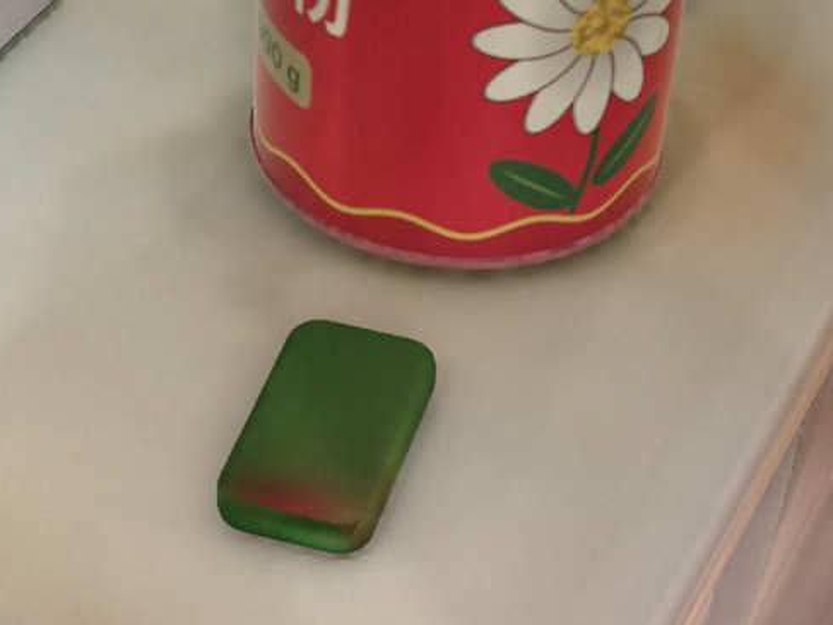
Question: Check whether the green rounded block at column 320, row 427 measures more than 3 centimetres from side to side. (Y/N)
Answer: Y

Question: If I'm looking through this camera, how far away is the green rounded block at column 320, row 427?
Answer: 70.1 centimetres

